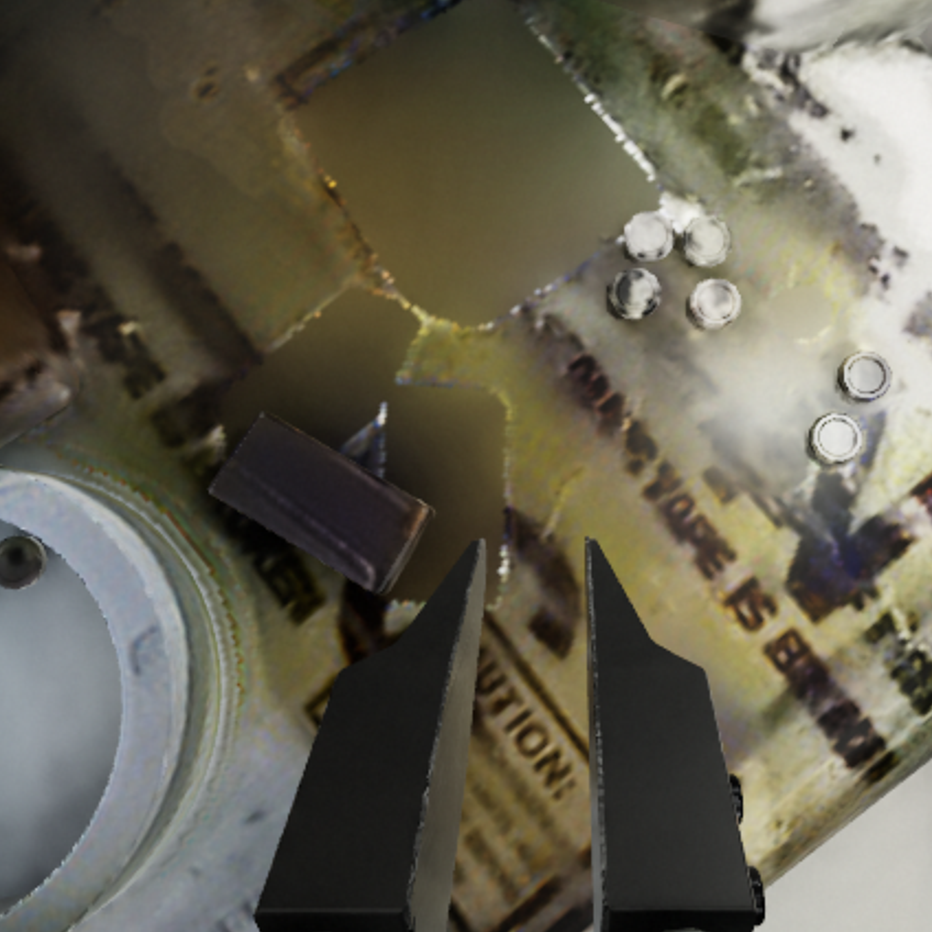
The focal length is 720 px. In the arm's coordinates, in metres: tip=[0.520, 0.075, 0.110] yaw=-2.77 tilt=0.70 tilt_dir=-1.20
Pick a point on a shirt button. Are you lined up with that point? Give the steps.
Shirt button: pixel (831, 434)
Going straight down, the gripper lands at: (541, 551)
Error right in the picture ≈ 0.057 m
Error up in the picture ≈ 0.023 m
Picture right, in the arm's axes = (cos(yaw), sin(yaw)) = (cos(-2.77), sin(-2.77)) = (-0.932, -0.363)
Picture up, in the arm's axes = (-sin(yaw), cos(yaw)) = (0.363, -0.932)
Move = error right × picture right + error up × picture up = 0.057 × (-0.932, -0.363) + 0.023 × (0.363, -0.932) = (-0.045, -0.042) m
Goal = tip + move = (0.520, 0.075) + (-0.045, -0.042) = (0.475, 0.033) m
Length of the move = √((-0.045)² + (-0.042)²) = 0.062 m
Lined up (within 0.02 m)? 0.062 ≥ 0.02, so no
